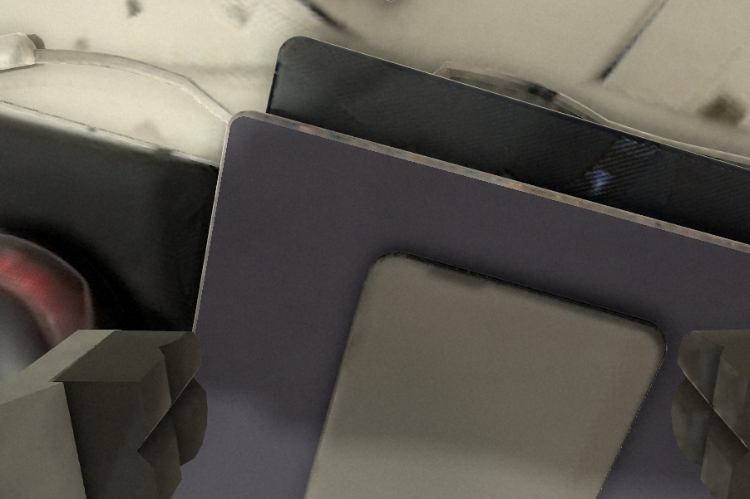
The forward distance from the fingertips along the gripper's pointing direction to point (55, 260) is 2.4 inches.
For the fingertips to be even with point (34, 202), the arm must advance 2.8 inches.
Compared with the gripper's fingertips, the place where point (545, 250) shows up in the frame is higher.
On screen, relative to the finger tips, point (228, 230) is higher.
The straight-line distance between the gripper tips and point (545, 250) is 2.0 inches.
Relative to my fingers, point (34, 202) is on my left.
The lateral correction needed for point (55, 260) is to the left.
